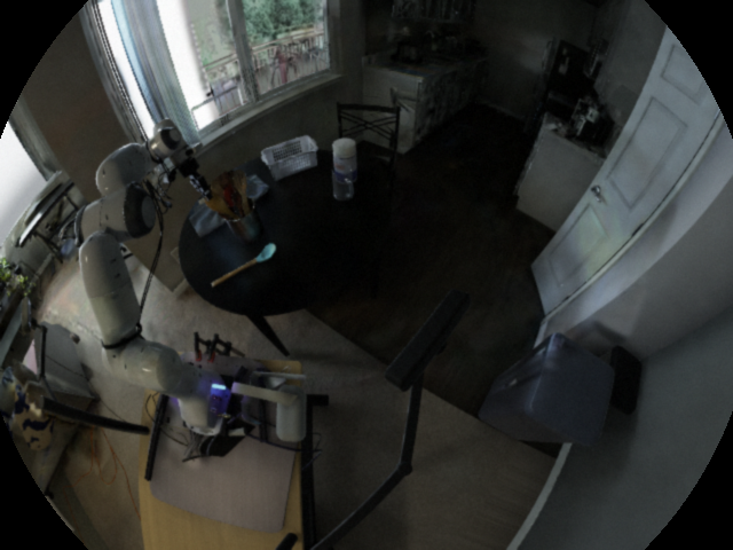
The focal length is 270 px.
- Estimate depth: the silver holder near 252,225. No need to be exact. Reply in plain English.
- The silver holder near 252,225 is at a depth of 40 in.
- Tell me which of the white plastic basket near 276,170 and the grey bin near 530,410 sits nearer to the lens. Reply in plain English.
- Of the two, the white plastic basket near 276,170 and the grey bin near 530,410, the one nearest the camera is the grey bin.
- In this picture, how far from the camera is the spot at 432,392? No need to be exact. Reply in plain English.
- Judging by eye, the spot at 432,392 is 58 in from the camera.
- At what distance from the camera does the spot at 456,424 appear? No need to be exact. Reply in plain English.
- The spot at 456,424 has a depth from the camera of 53 in.
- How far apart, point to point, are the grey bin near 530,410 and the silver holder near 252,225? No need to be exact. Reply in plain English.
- The distance separating the grey bin near 530,410 and the silver holder near 252,225 is roughly 52 in.
